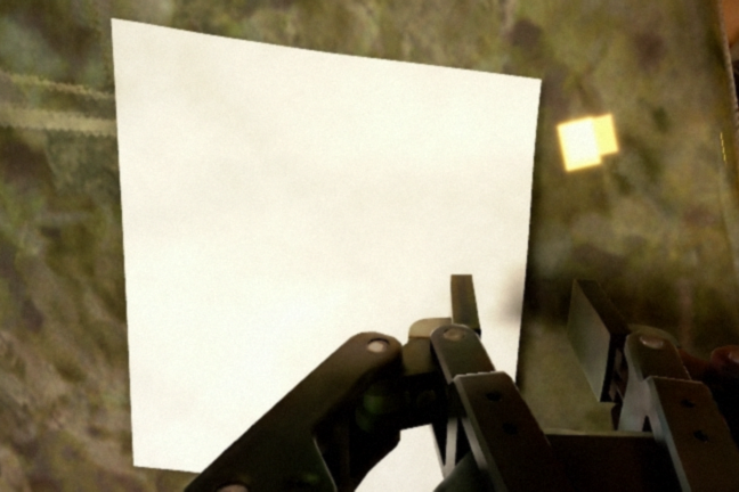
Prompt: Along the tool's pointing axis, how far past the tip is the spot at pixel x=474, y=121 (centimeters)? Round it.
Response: 3

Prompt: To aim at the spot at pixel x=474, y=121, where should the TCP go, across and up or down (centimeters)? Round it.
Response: left 1 / up 6

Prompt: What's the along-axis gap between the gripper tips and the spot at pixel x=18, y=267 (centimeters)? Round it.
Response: 3

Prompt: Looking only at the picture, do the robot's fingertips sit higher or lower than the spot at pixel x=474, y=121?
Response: lower

